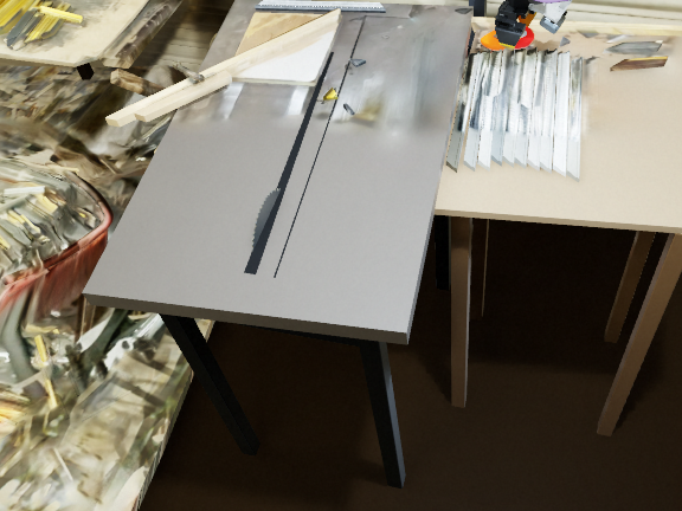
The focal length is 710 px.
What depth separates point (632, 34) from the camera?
1.654 metres

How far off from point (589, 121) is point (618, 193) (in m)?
0.213

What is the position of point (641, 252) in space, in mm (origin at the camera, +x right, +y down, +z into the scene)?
(797, -8, 1844)

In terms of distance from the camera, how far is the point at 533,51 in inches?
64.67

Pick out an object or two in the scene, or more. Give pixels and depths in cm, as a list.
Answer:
- light tan table [619,133]: 146.2 cm
- plywood board [308,47]: 168.6 cm
- silver metal moulding strip [354,6]: 177.9 cm

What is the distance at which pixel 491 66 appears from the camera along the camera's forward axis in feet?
5.319

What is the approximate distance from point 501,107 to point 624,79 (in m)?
0.295

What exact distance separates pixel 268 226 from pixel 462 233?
1.352 ft

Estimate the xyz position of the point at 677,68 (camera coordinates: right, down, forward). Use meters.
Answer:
(0.761, -0.424, 1.564)

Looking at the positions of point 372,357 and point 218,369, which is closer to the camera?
point 372,357

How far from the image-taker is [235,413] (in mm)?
1925

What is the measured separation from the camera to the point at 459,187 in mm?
1424

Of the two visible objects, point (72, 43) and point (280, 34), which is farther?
point (72, 43)

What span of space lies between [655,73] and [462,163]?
1.686ft

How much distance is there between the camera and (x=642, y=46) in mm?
1602

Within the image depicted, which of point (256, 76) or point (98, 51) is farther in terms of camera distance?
point (98, 51)

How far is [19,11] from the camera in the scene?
204.6cm

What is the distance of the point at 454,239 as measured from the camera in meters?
1.512
